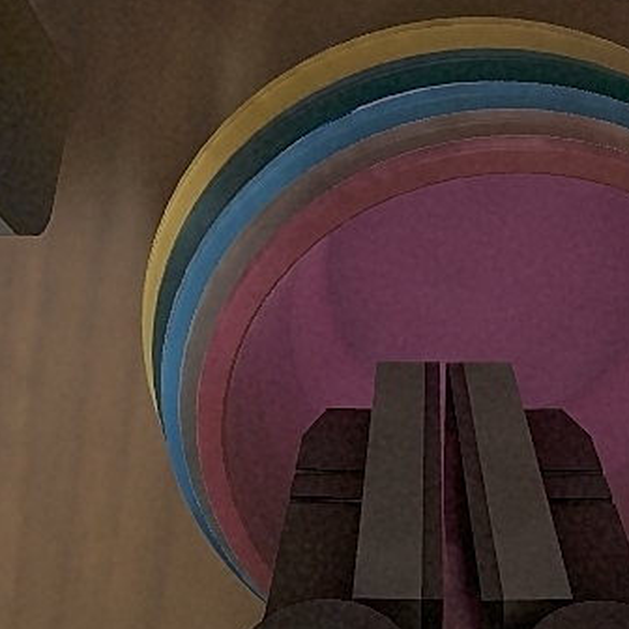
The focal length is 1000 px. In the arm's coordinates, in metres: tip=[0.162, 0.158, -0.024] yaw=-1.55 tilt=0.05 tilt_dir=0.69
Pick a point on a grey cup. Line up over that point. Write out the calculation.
Grey cup: pixel (227, 272)
Where the gripper would land: (439, 257)
Gap right in the picture ≈ -0.024 m
Gap up in the picture ≈ 0.017 m
Picture right, in the arm's axes = (cos(yaw), sin(yaw)) = (cos(-1.55), sin(-1.55)) = (0.021, -1.000)
Picture up, in the arm's axes = (-sin(yaw), cos(yaw)) = (1.000, 0.021)
Move = gap right × picture right + gap up × picture up = -0.024 × (0.021, -1.000) + 0.017 × (1.000, 0.021) = (0.016, 0.024) m
New position = tip + move = (0.162, 0.158) + (0.016, 0.024) = (0.178, 0.182) m
Length of the move = √(0.016² + 0.024²) = 0.029 m
Lined up to begin with (within 0.02 m)? 0.029 ≥ 0.02, so no
